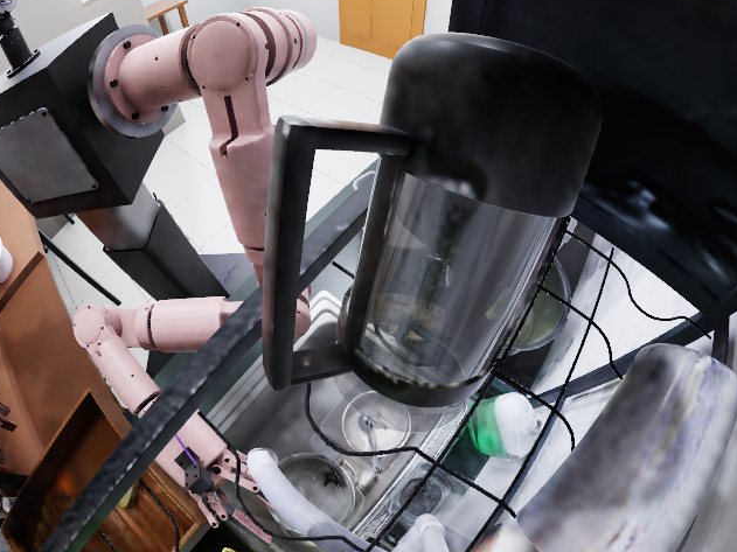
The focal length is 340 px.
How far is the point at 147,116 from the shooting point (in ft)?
1.214

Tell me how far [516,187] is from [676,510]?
0.407 ft

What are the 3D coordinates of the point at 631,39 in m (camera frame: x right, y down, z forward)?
(0.132, -0.118, 0.107)

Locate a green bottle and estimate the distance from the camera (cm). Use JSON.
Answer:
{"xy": [484, 421], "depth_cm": 50.4}

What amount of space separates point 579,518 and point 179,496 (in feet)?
2.013

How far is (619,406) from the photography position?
4.10 inches

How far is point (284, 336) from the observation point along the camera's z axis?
0.090 meters

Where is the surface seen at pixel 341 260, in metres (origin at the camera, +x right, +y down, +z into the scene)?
(-0.060, -0.034, 0.766)

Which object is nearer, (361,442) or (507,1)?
(507,1)

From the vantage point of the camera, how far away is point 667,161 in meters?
0.139

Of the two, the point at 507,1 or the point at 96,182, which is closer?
the point at 507,1

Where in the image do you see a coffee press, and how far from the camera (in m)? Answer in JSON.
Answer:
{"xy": [421, 353], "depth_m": 0.101}

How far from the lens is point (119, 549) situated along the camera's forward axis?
15.81 inches

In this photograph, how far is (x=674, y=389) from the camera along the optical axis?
0.086 metres

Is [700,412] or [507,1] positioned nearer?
[700,412]

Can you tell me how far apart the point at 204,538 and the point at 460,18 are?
81.8 centimetres

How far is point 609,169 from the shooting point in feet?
0.566

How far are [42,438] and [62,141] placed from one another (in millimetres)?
767

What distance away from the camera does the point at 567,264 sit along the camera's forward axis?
2.504ft
